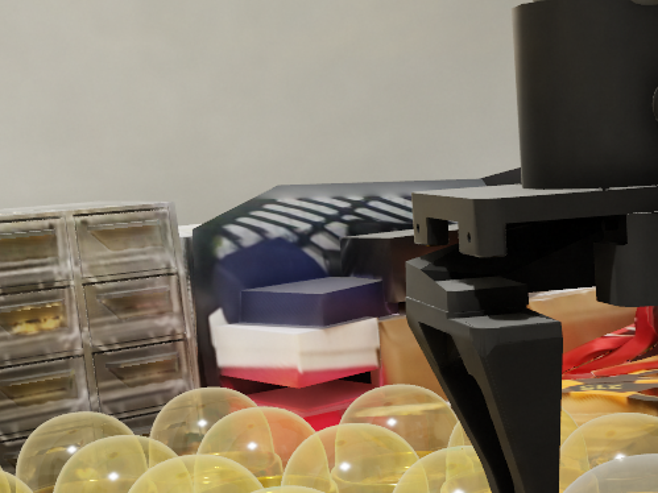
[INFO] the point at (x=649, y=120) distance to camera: 36 cm
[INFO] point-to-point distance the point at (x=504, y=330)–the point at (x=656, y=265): 4 cm
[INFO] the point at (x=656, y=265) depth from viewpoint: 36 cm
